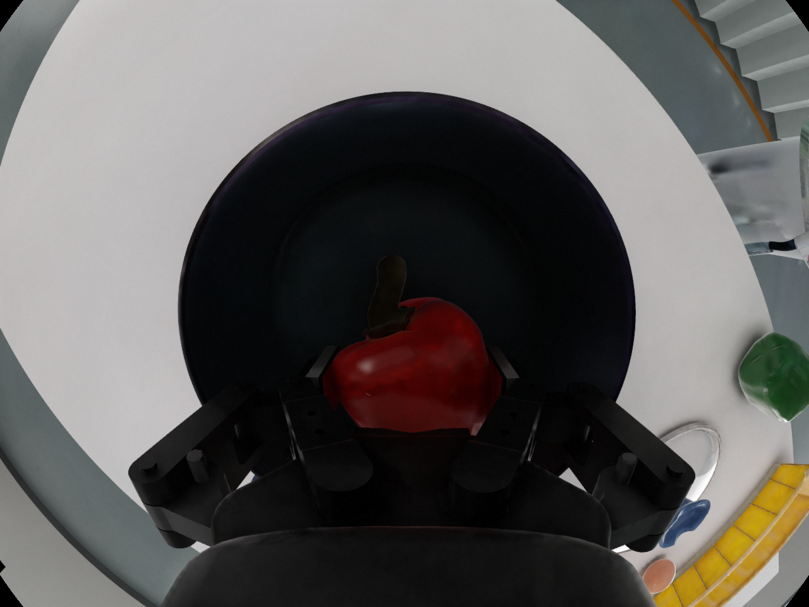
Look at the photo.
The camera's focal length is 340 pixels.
> Quick one: fingertip distance to the green bell pepper at (761, 368)?
[A] 16.5 inches
[B] 11.7 inches
[B] 11.7 inches
